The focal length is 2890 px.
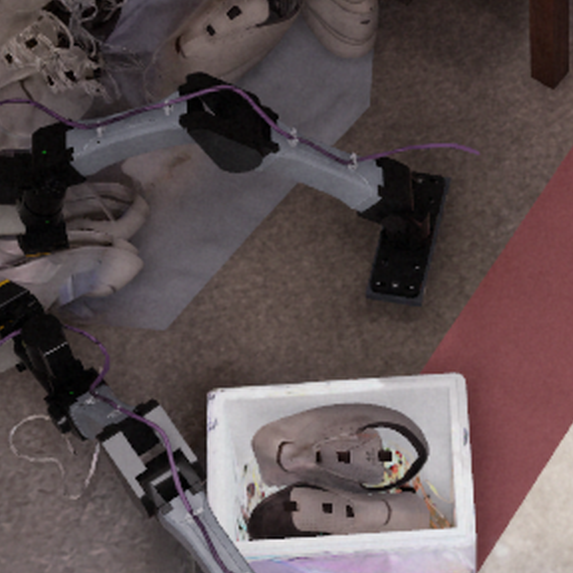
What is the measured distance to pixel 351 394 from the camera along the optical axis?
3.901 meters

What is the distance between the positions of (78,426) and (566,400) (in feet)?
2.254

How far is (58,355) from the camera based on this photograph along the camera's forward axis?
12.770ft

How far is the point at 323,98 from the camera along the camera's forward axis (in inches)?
170.30

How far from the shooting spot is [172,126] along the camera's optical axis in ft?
12.402

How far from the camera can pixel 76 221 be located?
13.625 ft

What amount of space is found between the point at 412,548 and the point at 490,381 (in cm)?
37.7

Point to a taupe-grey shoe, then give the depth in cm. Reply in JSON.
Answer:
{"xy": [339, 436], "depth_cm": 385.6}

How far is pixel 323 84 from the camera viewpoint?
4.338 meters

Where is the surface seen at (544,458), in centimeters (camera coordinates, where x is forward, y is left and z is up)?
(399.8, -35.6, -23.8)

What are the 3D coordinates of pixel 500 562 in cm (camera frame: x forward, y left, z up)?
(392.8, -29.0, -37.4)

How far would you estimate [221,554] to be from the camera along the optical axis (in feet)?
12.036

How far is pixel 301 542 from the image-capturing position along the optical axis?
3785 mm

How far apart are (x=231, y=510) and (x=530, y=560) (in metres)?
0.412

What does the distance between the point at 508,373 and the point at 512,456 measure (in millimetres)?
132
